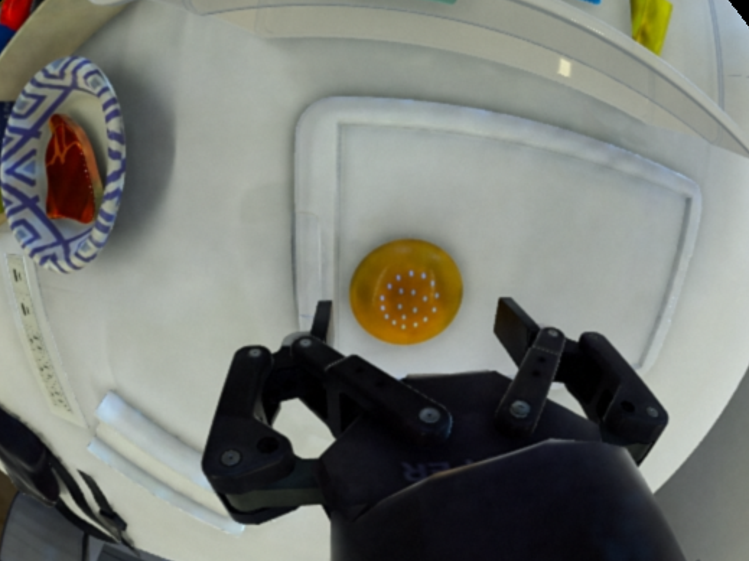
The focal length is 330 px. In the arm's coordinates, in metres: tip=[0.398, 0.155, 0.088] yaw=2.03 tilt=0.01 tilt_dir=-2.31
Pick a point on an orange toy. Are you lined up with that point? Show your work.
Orange toy: pixel (409, 303)
Going straight down, the gripper lands at: (411, 298)
Offset right in the picture: about -0.001 m
Offset up in the picture: about -0.003 m
Picture right, in the arm's axes = (cos(yaw), sin(yaw)) = (cos(2.03), sin(2.03)) = (-0.443, 0.896)
Picture up, in the arm's axes = (-sin(yaw), cos(yaw)) = (-0.896, -0.443)
Move = offset right * picture right + offset up * picture up = -0.001 * (-0.443, 0.896) + (-0.003) * (-0.896, -0.443) = (0.003, 0.000) m
Goal = tip + move = (0.398, 0.155) + (0.003, 0.000) = (0.401, 0.155) m
Length of the move = sqrt(0.003^2 + 0.000^2) = 0.003 m
Lined up (within 0.02 m)? 0.003 < 0.02, so yes
